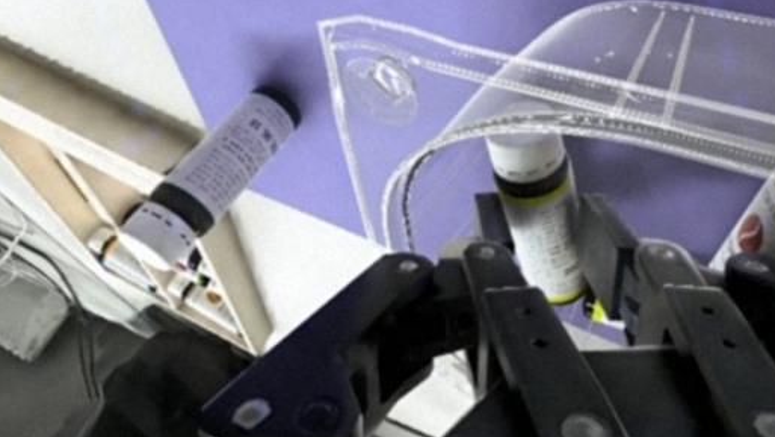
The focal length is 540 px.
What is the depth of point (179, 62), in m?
0.239
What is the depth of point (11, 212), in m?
0.673
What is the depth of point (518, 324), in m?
0.093
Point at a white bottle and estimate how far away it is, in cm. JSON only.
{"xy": [197, 197], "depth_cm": 18.8}
